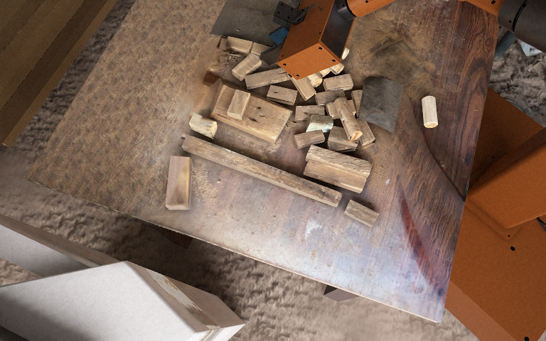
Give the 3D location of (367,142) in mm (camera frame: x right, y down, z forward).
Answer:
(151, -45, 621)

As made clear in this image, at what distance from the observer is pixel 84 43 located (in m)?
1.581

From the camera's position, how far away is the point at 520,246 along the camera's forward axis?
1043 millimetres

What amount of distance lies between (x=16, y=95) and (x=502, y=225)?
159.4 centimetres

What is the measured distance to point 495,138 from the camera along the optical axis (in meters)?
1.157

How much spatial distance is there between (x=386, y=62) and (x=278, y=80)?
0.633 feet

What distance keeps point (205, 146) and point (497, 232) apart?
866 mm

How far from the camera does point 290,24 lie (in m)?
0.629

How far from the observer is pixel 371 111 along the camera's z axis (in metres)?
0.636

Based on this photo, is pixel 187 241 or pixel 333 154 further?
pixel 187 241

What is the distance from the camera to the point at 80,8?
1.486m

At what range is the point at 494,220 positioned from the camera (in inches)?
41.60

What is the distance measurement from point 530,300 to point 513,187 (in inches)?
12.42

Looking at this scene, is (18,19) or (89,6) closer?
(18,19)

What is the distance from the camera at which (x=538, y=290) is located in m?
1.003

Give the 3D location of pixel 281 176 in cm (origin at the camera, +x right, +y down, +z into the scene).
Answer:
(1.2, 0.9, 59.1)
